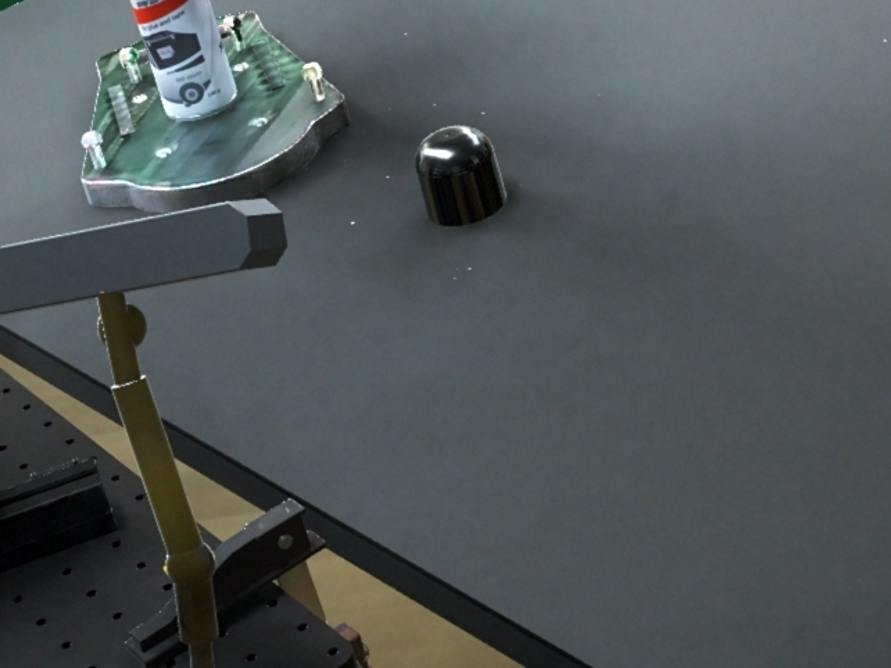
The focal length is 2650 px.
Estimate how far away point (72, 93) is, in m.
2.019
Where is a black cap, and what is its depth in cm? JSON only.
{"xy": [465, 188], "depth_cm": 168.0}
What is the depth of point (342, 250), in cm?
169.7
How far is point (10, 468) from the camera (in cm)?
151.0
